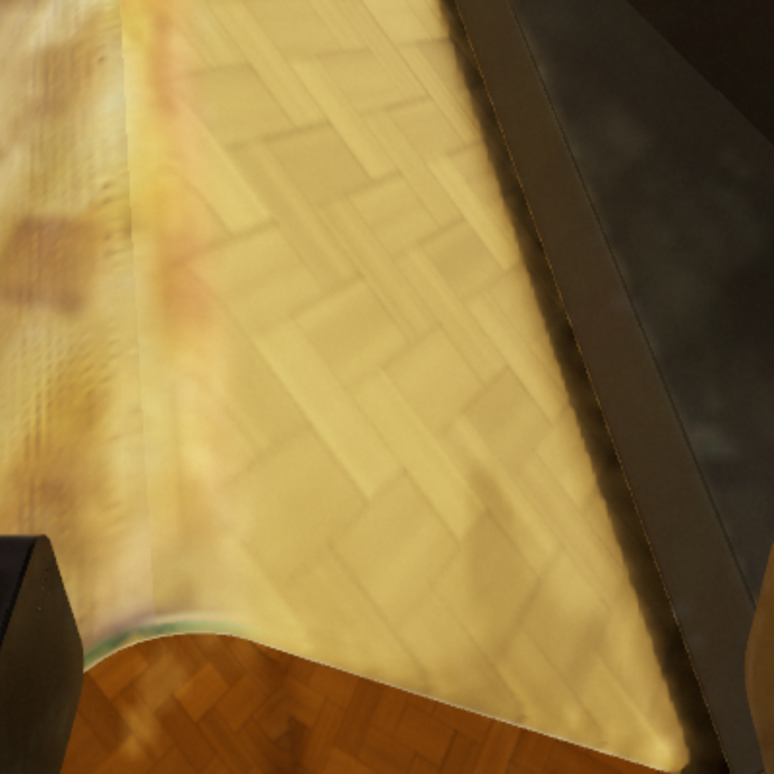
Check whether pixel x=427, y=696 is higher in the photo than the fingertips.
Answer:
no
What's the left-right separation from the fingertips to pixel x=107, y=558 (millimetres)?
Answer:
left: 41
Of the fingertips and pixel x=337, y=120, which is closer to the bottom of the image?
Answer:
the fingertips
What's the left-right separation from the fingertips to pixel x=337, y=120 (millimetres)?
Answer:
left: 17
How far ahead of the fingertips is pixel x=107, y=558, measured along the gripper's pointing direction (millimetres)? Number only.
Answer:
26
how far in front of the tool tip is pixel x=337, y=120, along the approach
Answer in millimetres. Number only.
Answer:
165
